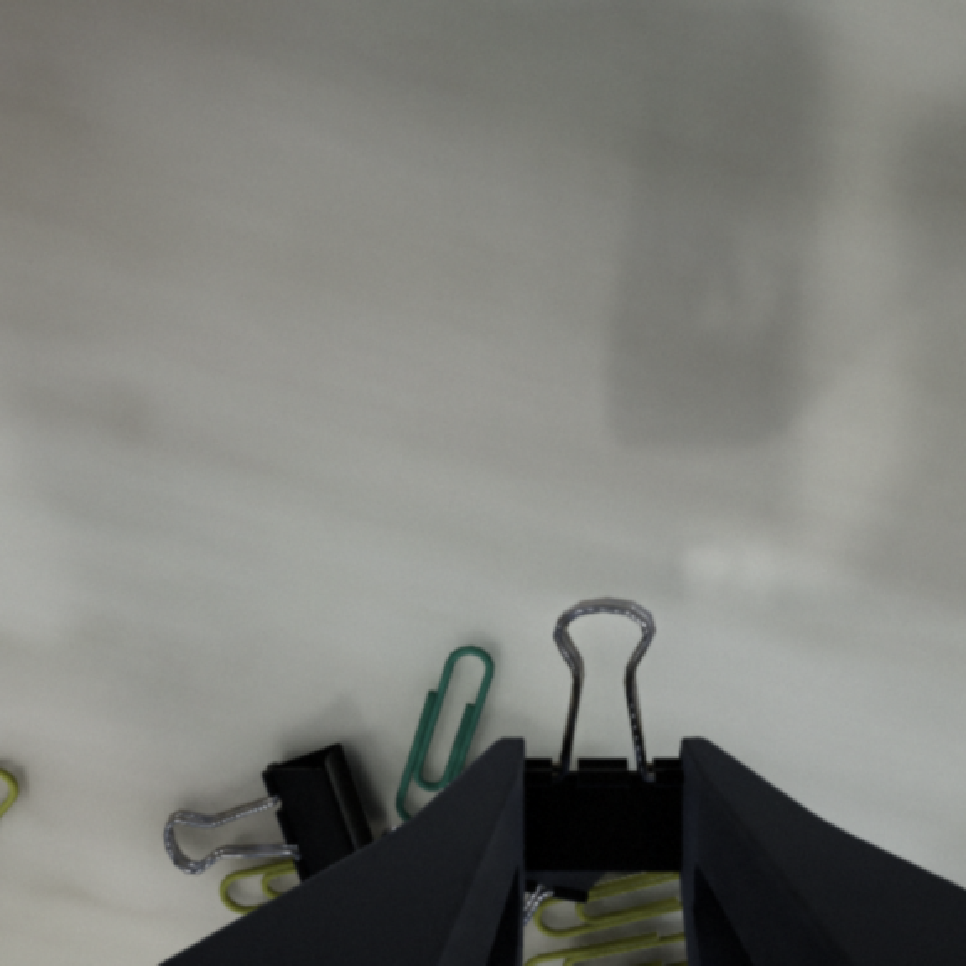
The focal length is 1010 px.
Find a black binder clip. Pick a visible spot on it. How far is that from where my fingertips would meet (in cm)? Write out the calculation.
Where the fingertips would meet: at (602, 787), depth ≈ 11.5 cm
Black binder clip: at (321, 795), depth ≈ 15.0 cm
Forward = object depth - fingertip depth = 15.0 - 11.5 = 3.5 cm
Right of the fingertips ≈ -4.1 cm
Down from the fingertips ≈ 1.2 cm
Distance = sqrt(forward^2 + right^2 + down^2) = sqrt(3.5^2 + (-4.1)^2 + 1.2^2) = 5.5 cm
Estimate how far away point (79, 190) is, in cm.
13.0
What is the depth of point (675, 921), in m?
0.17
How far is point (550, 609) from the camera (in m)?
0.15
